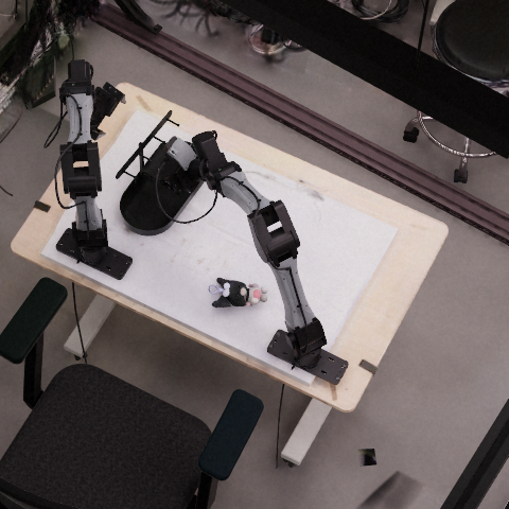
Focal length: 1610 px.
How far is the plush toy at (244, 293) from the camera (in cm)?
409.8
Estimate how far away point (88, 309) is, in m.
4.74
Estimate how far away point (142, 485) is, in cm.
409.5
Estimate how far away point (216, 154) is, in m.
3.98
